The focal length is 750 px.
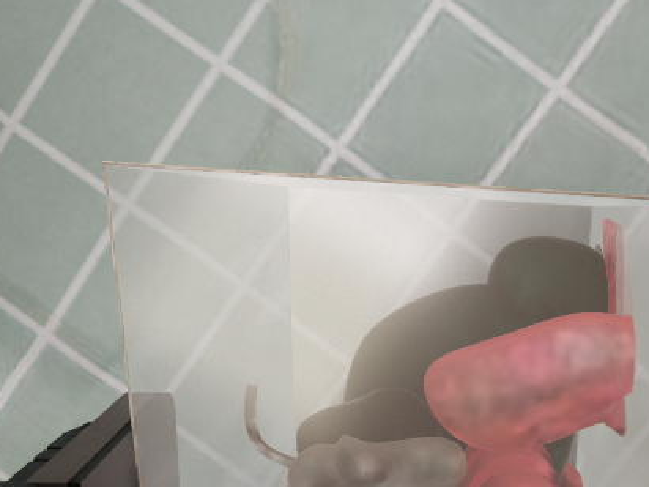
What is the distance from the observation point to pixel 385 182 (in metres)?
0.10

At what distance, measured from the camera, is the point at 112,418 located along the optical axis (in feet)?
0.36

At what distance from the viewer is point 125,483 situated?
0.334 ft

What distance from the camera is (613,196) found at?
0.299ft

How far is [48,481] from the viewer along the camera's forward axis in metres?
0.09

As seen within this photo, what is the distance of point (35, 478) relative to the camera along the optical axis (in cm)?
8.9
